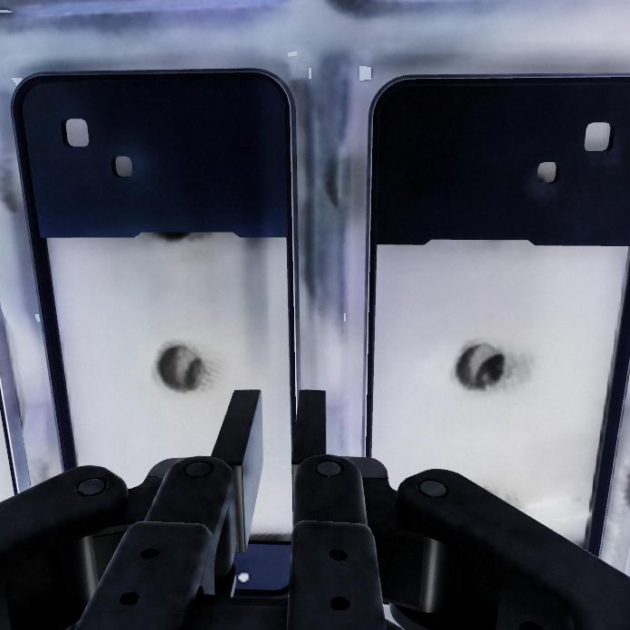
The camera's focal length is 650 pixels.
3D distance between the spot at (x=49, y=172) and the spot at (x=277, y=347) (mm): 80
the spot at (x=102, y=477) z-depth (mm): 114
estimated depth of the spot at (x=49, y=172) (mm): 179
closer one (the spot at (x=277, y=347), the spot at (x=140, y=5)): spot at (x=140, y=5)
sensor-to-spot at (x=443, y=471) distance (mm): 117
